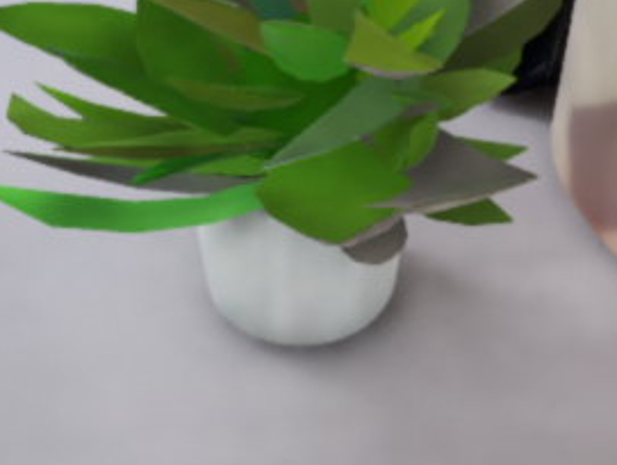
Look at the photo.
**Please report the distance between the lens and the spot at (69, 377). Give it in m. Tell me briefly.**
0.211 meters.

**I want the one farther from the camera, the spot at (46, 46) or the spot at (76, 304). Answer in a sentence.**
I think the spot at (76, 304).

**Are the camera and the small green plant at (358, 78) more than 0.4 meters apart? Write 1 for yes and 0 for no.**
0

**Where along the depth axis is the spot at (124, 19), counting from the camera? Give it in m. Answer in a sentence.**
It's roughly 0.192 meters from the lens.

**The spot at (335, 356) — depth? Give it in m. Answer in a sentence.**
I'd estimate 0.215 meters.

**i need the depth for the spot at (374, 49)
Give it in m. Tell me briefly.**
Estimated at 0.150 meters.

**Depth of the spot at (490, 356) from the viewer? Give it in m. Answer in a sentence.**
I'd estimate 0.215 meters.

**What distance separates the spot at (69, 377) from the spot at (335, 356)? Give it in m. Tell me briefly.**
About 0.064 meters, straight-line.

